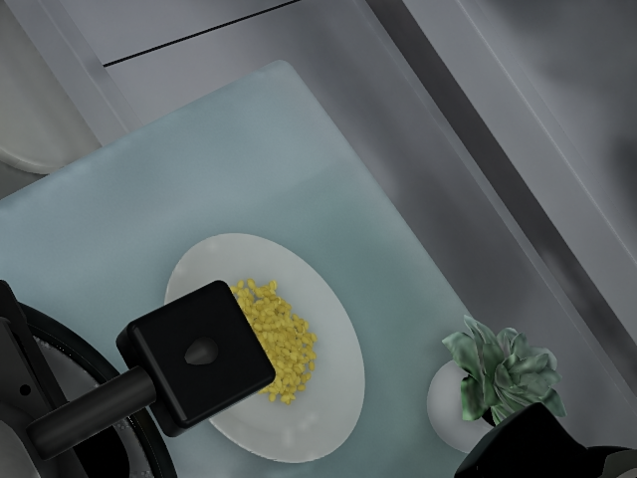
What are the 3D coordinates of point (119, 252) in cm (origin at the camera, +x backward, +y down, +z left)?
(-73.7, 0.8, 11.9)

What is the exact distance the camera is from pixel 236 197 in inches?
32.42

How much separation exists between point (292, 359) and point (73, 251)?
0.154m

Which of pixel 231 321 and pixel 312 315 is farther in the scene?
pixel 312 315

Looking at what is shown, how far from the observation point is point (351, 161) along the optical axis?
92.2 cm

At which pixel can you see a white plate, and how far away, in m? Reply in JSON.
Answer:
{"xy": [257, 432], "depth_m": 0.728}

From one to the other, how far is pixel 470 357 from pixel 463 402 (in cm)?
3.1

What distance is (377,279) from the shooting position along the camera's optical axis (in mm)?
879

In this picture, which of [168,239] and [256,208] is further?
[256,208]

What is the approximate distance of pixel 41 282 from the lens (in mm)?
691

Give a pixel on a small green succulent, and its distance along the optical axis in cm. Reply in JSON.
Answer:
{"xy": [493, 393], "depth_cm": 80.3}

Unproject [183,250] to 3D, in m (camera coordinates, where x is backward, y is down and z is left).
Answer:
(-0.771, 0.007, 0.084)

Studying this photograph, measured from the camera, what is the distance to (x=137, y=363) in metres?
0.427

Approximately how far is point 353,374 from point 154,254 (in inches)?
5.98

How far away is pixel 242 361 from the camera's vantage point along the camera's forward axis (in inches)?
17.04

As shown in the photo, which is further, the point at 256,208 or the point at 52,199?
the point at 256,208

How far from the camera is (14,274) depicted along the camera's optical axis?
26.83 inches

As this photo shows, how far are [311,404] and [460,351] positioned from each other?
0.111 metres

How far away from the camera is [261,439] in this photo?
72.5cm
